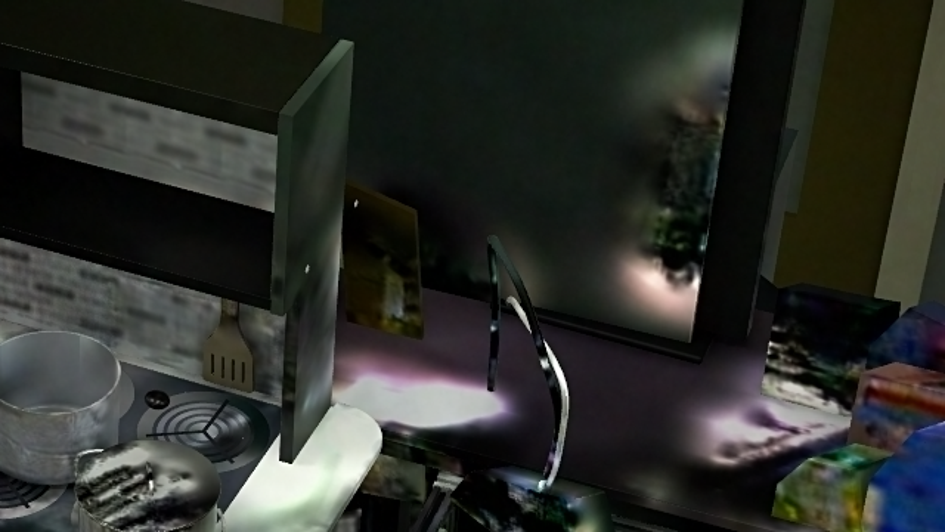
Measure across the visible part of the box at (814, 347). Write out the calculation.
Actual size ≈ 9.4 cm
Edge pixels: (769, 338), (866, 358)
Size in pixels = sqrt((866 - 769)^2 + (358 - 338)^2) = 99 px
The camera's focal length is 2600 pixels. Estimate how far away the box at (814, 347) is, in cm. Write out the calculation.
Depth = focal length * actual size / size in pixels = 2600 * 9.4 / 99 = 246.9 cm
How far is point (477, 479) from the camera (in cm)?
223.5
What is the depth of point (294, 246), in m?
2.135
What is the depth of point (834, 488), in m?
2.315
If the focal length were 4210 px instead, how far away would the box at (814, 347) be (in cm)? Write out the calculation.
Depth = focal length * actual size / size in pixels = 4210 * 9.4 / 99 = 399.7 cm
